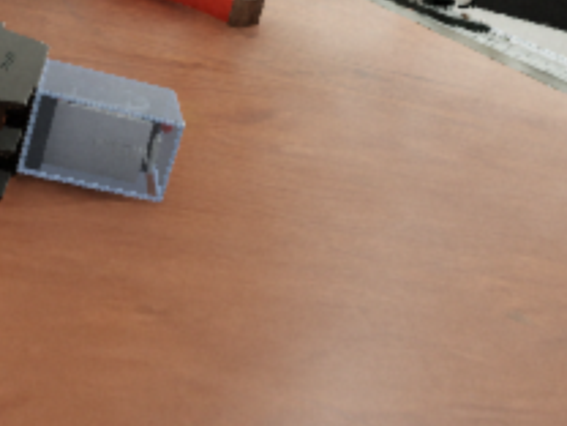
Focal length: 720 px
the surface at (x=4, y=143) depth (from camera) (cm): 15
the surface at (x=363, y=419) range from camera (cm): 13
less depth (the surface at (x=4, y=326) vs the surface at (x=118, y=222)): surface at (x=4, y=326)
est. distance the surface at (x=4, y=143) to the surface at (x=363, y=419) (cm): 9
